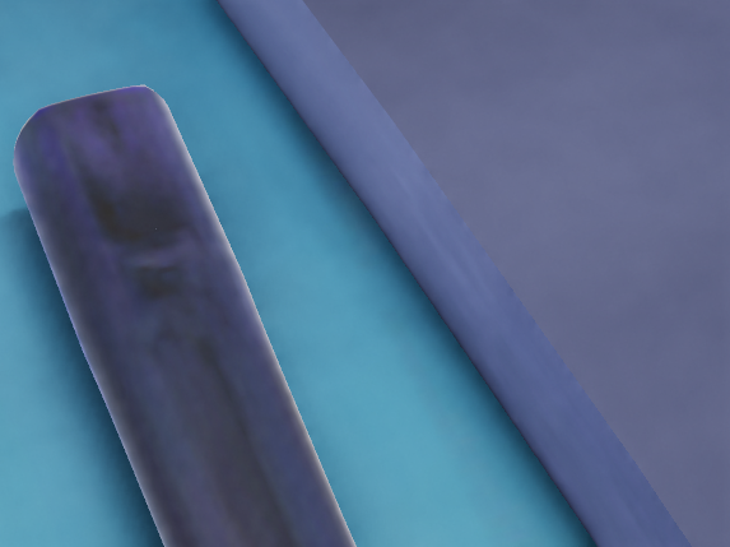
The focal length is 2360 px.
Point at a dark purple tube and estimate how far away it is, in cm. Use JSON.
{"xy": [200, 437], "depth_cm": 40.9}
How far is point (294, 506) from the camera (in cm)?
40.1
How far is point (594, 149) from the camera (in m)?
0.451
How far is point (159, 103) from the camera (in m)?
0.459
